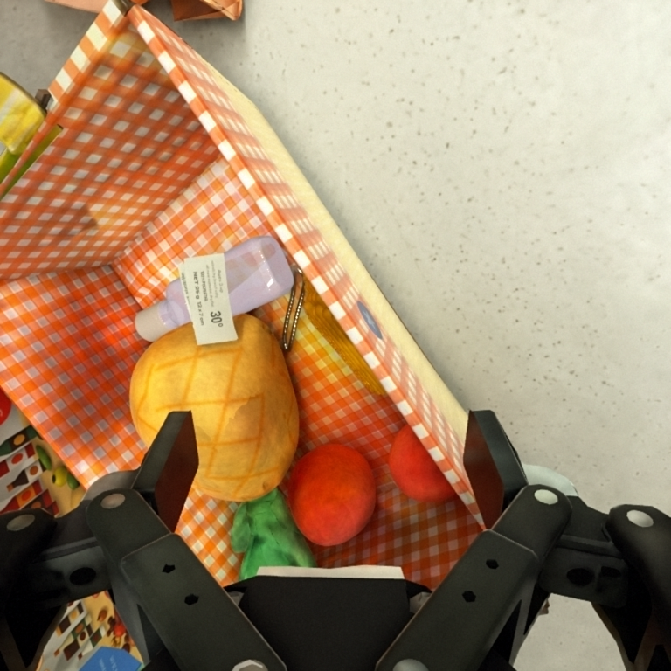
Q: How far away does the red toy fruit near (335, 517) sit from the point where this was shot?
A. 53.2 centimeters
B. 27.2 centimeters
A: B.
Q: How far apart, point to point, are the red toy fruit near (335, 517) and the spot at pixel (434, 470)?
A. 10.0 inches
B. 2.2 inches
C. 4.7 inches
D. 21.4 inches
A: B.
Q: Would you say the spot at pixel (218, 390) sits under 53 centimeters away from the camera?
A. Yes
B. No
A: A.
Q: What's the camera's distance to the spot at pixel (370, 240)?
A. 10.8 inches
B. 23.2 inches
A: A.
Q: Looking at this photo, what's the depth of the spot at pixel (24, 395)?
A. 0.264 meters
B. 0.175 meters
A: A.
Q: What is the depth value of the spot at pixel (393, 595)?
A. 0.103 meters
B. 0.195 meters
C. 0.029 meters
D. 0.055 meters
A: A.
